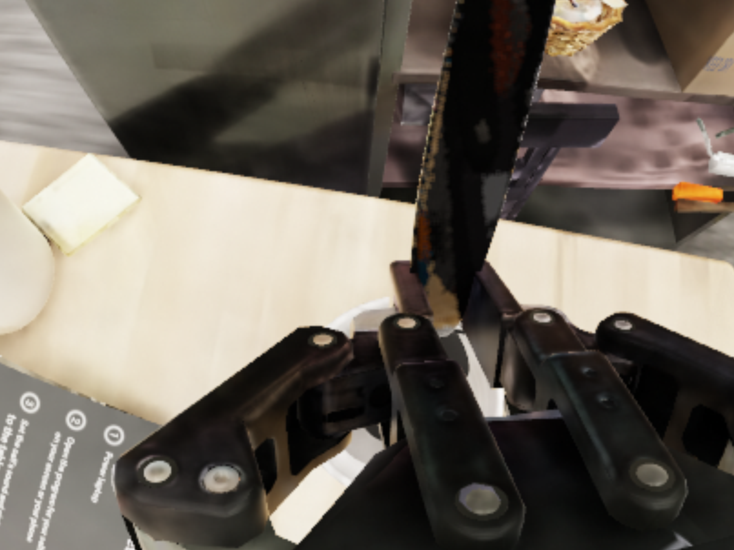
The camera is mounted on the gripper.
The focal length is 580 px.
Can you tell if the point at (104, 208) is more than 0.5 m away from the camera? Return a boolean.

false

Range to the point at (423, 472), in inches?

3.1

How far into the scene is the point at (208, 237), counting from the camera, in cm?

34.3

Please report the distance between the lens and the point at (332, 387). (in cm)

11.5

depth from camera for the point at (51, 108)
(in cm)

145.5

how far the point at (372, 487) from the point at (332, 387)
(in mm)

34

